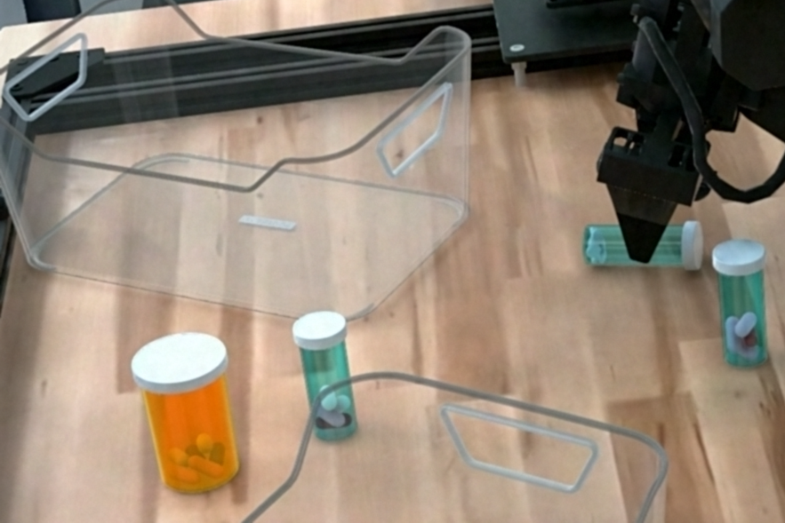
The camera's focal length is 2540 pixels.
Can I get the width of the large orange medicine bottle at [208, 431]? Round it.
approx. 4 cm

What's the minimum gripper opening that fits around the teal medicine bottle at [740, 344]? Round it.
approx. 2 cm

Give me the range from the camera to the teal medicine bottle at [740, 344]. Round it.
approx. 128 cm

